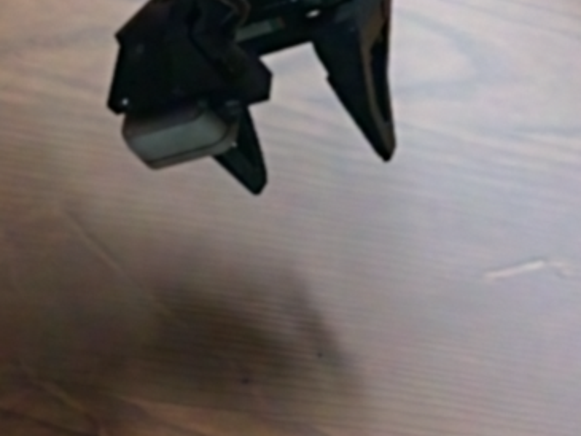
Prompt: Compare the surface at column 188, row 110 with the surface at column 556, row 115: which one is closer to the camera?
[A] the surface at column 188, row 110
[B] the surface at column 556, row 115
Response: A

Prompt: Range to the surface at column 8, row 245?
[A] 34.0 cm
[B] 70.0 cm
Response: B

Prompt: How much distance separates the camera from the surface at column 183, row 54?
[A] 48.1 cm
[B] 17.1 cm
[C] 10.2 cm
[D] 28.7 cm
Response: A

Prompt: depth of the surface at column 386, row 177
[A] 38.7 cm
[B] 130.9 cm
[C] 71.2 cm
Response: C

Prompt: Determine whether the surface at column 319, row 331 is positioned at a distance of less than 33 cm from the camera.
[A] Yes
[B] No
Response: B

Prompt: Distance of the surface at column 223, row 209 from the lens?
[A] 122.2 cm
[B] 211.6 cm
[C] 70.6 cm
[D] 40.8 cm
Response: C

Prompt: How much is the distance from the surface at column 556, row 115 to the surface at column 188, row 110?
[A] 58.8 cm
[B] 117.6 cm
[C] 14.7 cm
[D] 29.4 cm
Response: D

